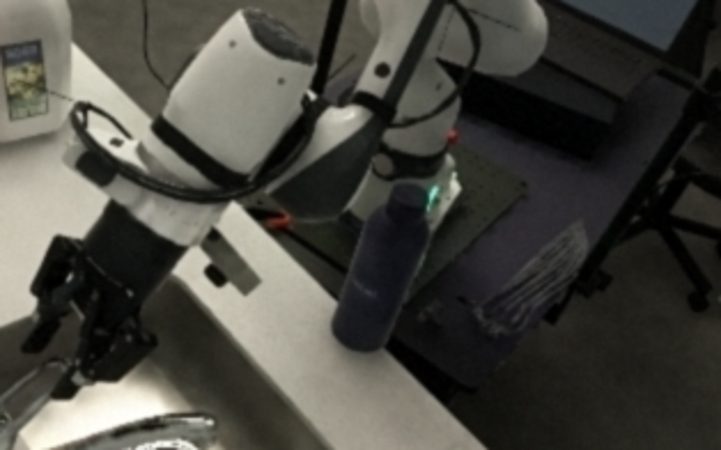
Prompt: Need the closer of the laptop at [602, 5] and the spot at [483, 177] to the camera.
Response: spot at [483, 177]

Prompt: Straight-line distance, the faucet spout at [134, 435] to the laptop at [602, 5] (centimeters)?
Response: 153

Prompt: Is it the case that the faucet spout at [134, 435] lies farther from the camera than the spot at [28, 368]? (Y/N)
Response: N

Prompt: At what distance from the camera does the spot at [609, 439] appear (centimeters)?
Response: 217

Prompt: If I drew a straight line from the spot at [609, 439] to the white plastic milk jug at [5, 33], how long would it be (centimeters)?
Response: 177

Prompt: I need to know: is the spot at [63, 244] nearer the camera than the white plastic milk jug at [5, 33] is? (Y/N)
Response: Y

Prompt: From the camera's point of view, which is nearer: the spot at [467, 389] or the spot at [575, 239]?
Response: spot at [467, 389]

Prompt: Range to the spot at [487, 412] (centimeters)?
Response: 214

